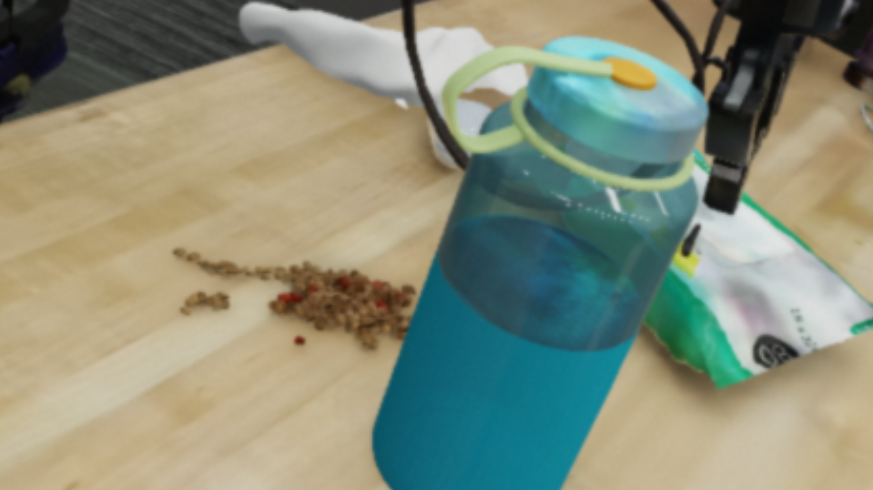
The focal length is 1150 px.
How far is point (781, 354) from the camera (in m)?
0.66
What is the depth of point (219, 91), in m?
0.76
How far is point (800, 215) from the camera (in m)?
0.88
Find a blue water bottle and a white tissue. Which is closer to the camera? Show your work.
Blue water bottle: at (524, 312), depth ≈ 44.1 cm
White tissue: at (337, 57), depth ≈ 80.2 cm
Comparison: 44.1 < 80.2
Closer: blue water bottle
